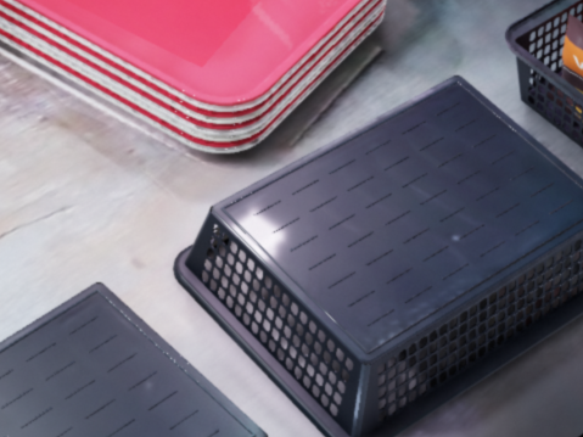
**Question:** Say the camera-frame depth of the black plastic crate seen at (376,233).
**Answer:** 6.1 feet.

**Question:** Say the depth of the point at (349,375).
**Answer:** 5.8 feet.

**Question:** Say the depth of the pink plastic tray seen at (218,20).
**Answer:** 6.8 feet.

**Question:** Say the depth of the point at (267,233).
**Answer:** 6.0 feet.

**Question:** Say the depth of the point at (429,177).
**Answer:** 6.2 feet.

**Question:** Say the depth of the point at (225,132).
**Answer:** 6.5 feet.

